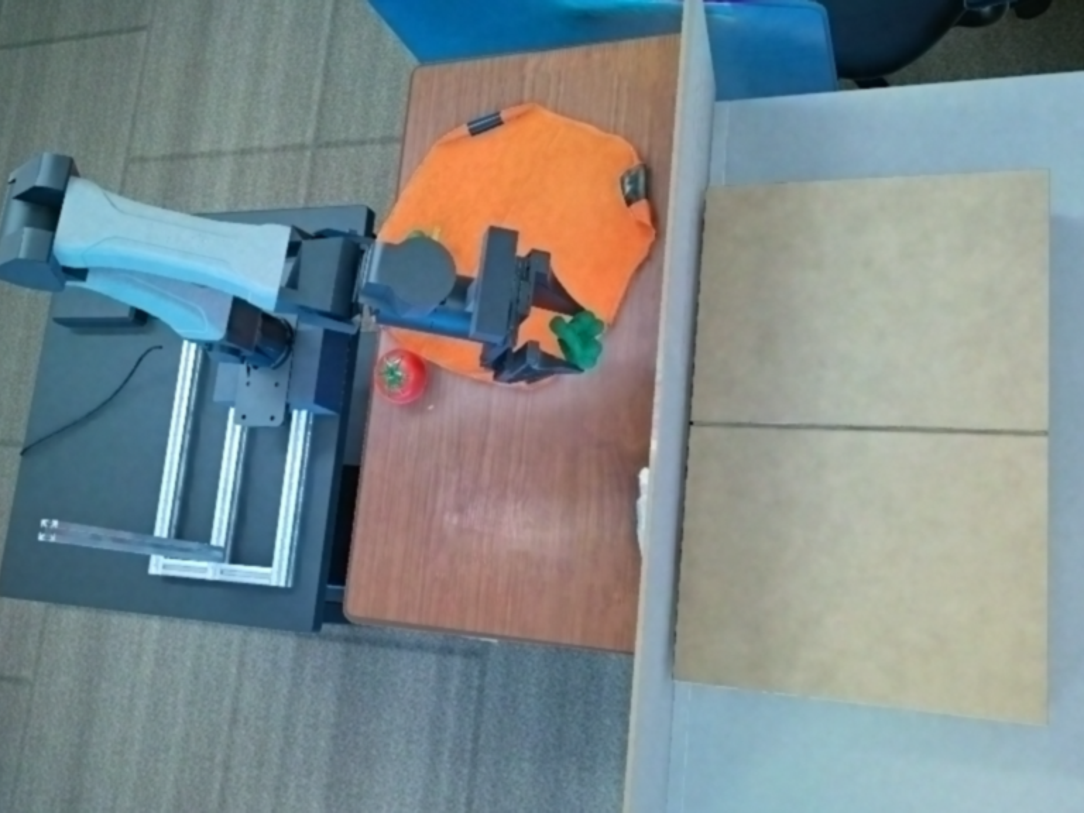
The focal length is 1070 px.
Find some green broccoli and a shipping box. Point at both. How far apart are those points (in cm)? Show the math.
Green broccoli: pixel (586, 328), depth: about 101.0 cm
Shipping box: pixel (878, 500), depth: about 99.2 cm
Difference in the image plane: about 31.3 cm
Depth difference = 101.0 - 99.2 = 1.8 cm
Straight-line distance = sqrt(difference in the image plane^2 + depth difference^2) = sqrt(31.3^2 + 1.8^2) = 31.4 cm
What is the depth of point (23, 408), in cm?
240.2
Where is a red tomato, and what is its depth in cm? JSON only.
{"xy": [407, 369], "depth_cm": 114.0}
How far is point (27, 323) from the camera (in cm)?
245.2
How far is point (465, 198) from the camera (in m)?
1.210
